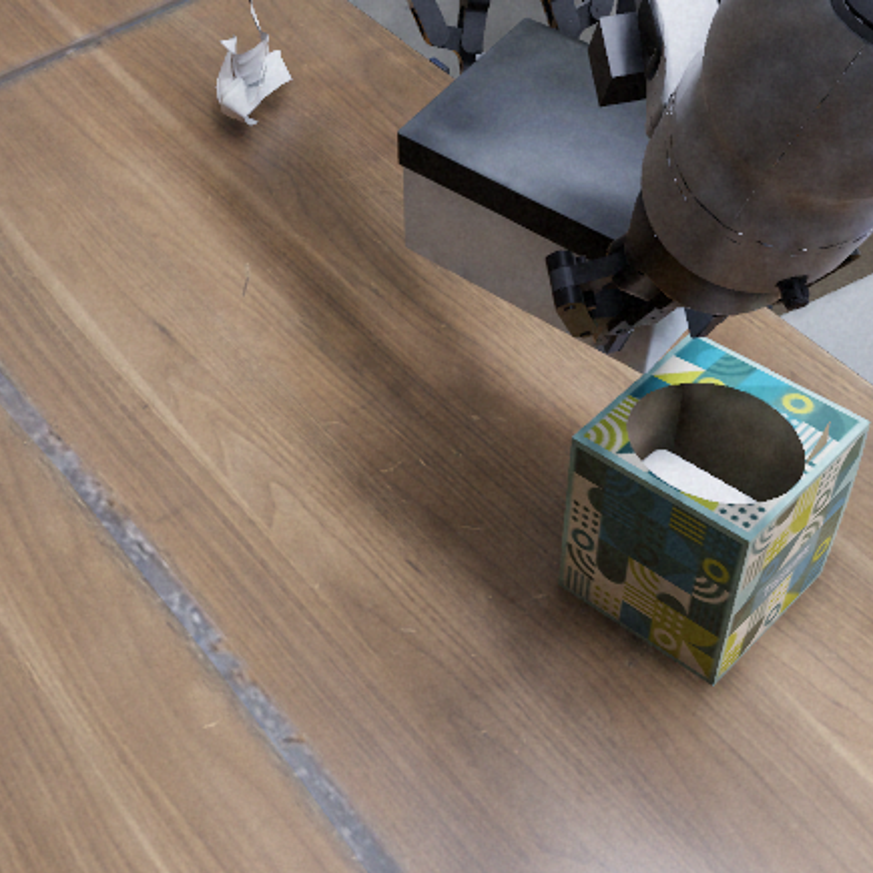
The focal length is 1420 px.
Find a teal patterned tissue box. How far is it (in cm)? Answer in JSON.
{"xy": [723, 556], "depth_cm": 73.3}
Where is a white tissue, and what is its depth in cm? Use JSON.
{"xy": [243, 95], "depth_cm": 116.5}
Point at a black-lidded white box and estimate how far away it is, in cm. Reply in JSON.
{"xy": [456, 225], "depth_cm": 75.5}
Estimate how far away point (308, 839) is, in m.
0.782
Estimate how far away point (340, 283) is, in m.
1.062
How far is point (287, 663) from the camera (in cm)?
85.5
